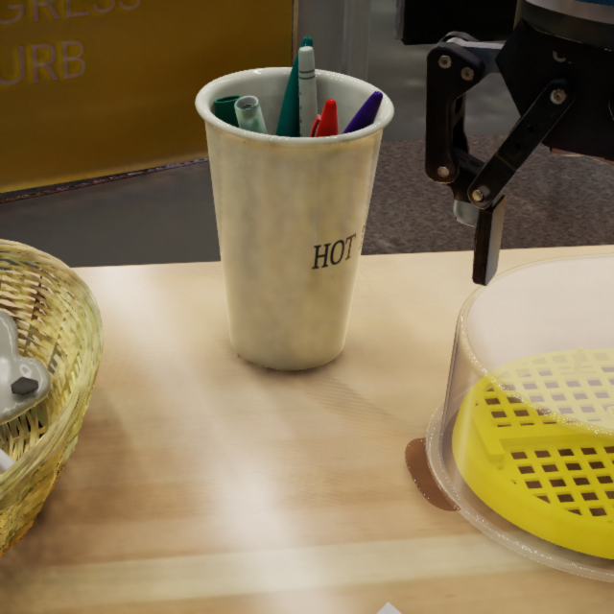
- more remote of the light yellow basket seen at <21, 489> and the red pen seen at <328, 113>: red pen
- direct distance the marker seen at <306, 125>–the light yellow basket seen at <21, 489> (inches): 9.8
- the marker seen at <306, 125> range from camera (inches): 28.5
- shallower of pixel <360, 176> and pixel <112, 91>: pixel <360, 176>
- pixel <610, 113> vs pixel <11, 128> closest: pixel <610, 113>
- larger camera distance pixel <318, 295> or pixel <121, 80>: pixel <121, 80>
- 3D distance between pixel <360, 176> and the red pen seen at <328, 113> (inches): 1.6
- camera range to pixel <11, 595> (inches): 23.3
